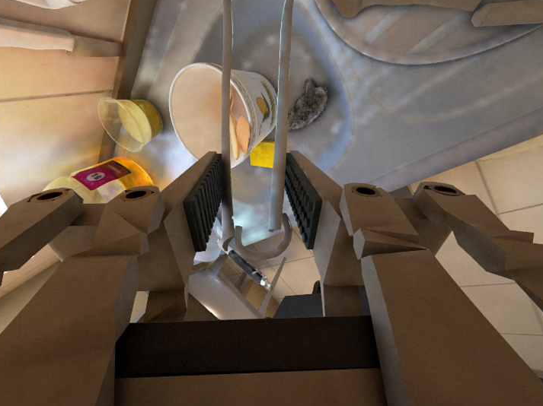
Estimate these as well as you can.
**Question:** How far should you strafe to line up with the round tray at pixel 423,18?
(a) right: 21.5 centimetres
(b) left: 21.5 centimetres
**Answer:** (a)

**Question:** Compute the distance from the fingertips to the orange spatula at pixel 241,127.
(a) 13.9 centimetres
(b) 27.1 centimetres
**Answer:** (b)

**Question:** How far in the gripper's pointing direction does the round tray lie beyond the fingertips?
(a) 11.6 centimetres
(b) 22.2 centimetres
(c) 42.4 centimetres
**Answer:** (b)

